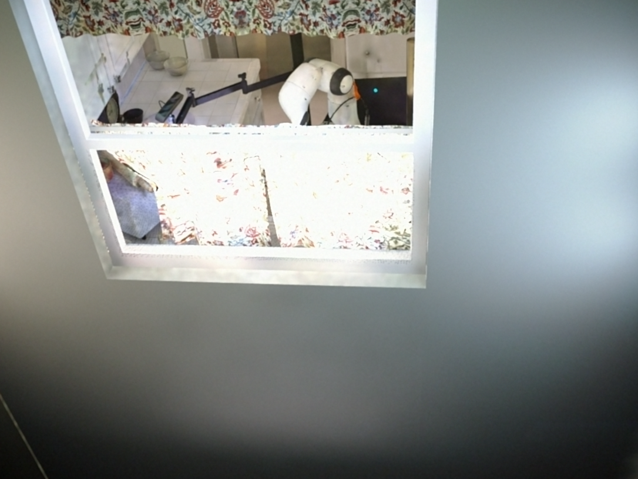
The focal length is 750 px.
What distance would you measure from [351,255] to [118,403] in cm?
110.3

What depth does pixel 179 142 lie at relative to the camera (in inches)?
77.39

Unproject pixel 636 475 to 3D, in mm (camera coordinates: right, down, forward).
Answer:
(1141, 846, 2661)

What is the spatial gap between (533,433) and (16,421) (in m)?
1.90

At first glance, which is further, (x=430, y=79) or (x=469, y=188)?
(x=469, y=188)

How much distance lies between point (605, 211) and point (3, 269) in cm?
174.3

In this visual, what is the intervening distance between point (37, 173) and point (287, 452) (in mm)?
1398

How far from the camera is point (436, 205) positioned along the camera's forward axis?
6.377 ft

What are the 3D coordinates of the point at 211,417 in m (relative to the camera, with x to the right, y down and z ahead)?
(-0.387, 0.639, 2.695)

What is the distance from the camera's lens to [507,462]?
2.69m

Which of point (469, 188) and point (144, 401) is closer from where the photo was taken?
point (469, 188)

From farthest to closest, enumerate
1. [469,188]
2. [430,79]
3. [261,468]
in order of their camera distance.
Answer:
[261,468] → [469,188] → [430,79]

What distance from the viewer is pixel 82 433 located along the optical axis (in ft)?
9.36

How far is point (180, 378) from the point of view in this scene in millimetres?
2557

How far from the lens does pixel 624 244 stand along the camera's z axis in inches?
77.25

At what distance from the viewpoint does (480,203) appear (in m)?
1.92

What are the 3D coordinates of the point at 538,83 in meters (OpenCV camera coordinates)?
(0.498, -0.353, 1.680)

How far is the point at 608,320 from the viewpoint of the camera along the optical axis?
2.16m

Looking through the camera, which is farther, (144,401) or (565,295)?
(144,401)

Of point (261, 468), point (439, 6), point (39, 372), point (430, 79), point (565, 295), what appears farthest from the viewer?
point (261, 468)

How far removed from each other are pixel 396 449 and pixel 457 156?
4.294 feet

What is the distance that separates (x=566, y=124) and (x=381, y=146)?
45.4cm

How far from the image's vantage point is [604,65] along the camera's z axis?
163.3 centimetres
